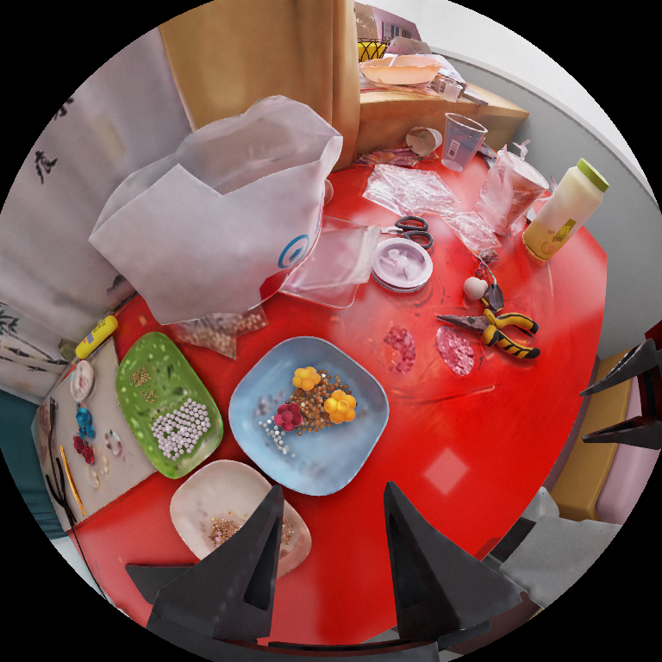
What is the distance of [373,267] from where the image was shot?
0.907 feet

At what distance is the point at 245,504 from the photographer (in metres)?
0.192

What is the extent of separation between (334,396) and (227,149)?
27.1cm

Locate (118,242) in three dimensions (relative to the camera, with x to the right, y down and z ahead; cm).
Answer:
(-20.6, -8.6, 15.9)

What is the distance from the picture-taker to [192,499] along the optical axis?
186 millimetres

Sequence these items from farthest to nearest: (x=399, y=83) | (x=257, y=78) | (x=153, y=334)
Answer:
(x=399, y=83) > (x=153, y=334) > (x=257, y=78)

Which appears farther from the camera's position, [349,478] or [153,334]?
[153,334]

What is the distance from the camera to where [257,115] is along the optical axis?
5.97 inches

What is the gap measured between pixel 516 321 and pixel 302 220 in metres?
0.286

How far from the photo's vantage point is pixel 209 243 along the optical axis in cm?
18.1

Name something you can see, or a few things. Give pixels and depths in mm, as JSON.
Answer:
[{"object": "pink dish", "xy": [209, 484], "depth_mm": 196}, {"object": "spool", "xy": [410, 270], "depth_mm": 289}, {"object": "white bag", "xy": [199, 213], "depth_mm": 170}, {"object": "clear plastic cup", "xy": [477, 133], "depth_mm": 289}, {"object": "green dish", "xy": [163, 355], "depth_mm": 251}, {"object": "blue dish", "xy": [330, 458], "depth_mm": 213}]

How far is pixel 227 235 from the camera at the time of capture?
0.178 m

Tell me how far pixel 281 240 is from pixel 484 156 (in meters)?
0.635

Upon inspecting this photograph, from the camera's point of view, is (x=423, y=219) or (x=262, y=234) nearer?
(x=262, y=234)

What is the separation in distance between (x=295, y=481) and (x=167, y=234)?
0.255 meters

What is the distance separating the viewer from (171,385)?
238mm

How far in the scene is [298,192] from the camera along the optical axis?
16.6 cm

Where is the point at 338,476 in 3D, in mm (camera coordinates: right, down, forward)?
(7, 135, 197)
